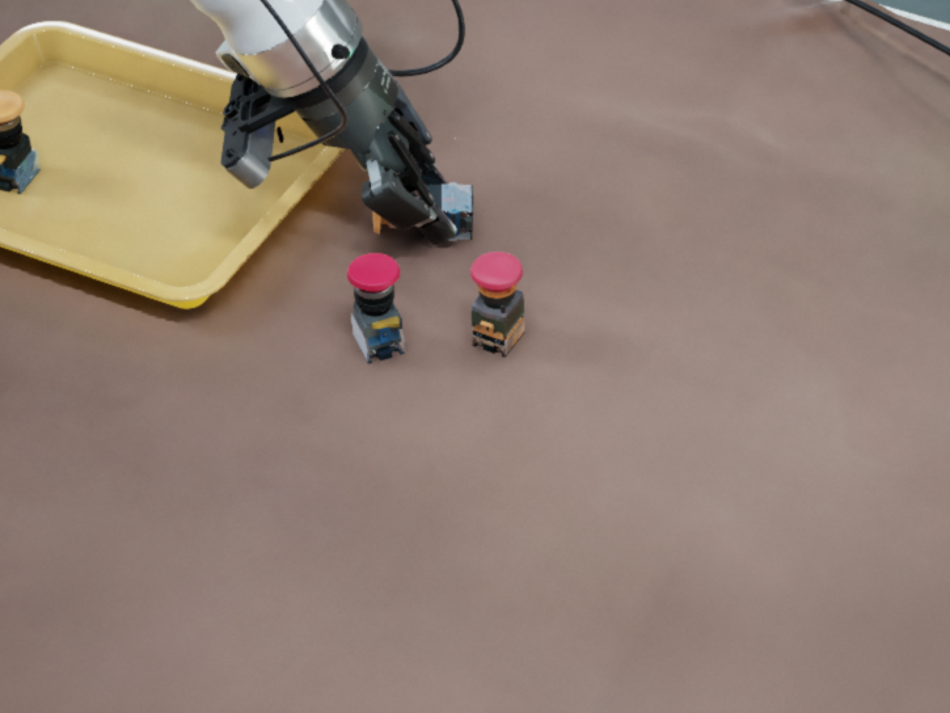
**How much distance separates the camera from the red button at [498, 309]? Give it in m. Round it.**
about 1.6 m

